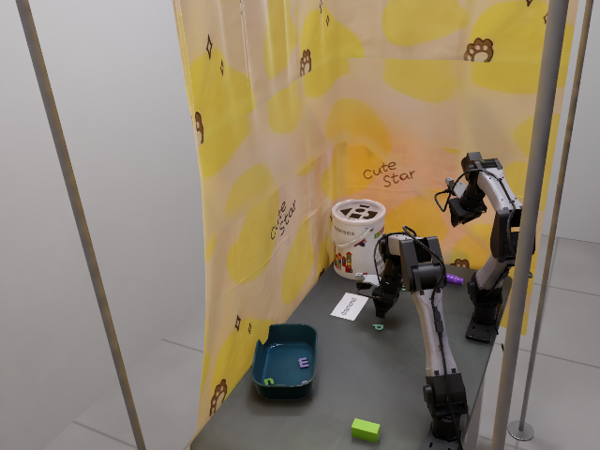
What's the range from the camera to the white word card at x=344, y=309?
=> It's roughly 1.79 m from the lens.
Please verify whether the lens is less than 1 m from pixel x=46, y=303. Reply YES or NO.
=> NO
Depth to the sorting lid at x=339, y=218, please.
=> It's about 1.86 m away.
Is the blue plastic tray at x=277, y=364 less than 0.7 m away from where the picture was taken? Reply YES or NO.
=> NO
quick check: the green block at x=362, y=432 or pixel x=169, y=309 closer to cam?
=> The green block at x=362, y=432, by the look of it.
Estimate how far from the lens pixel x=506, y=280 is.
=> About 1.88 m from the camera.
